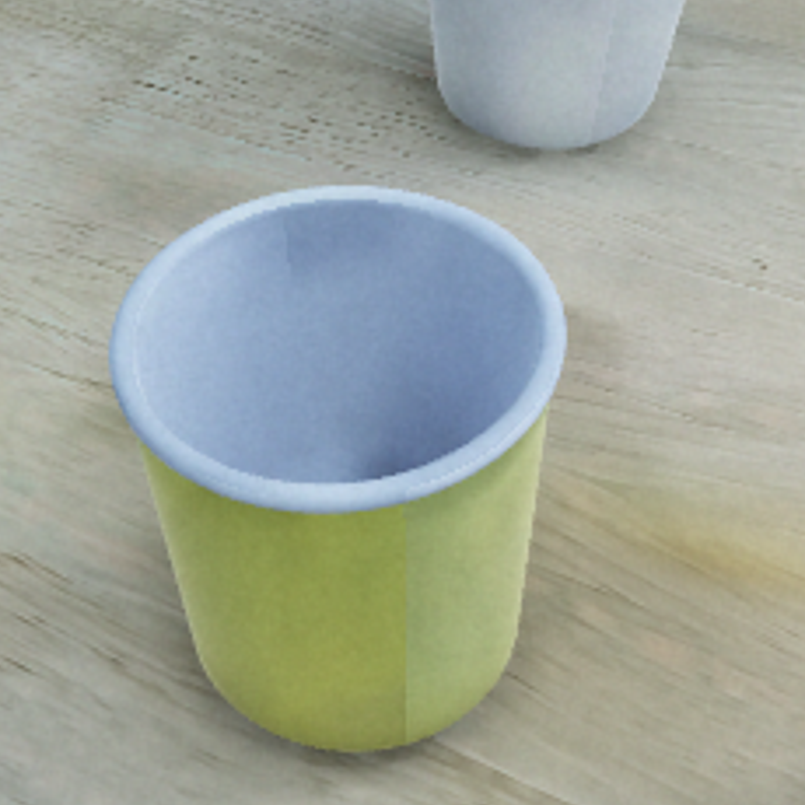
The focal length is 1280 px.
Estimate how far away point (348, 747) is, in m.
0.257
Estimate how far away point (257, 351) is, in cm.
25.6
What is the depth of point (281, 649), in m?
0.231
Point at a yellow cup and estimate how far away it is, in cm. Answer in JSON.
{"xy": [271, 393], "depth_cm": 26.7}
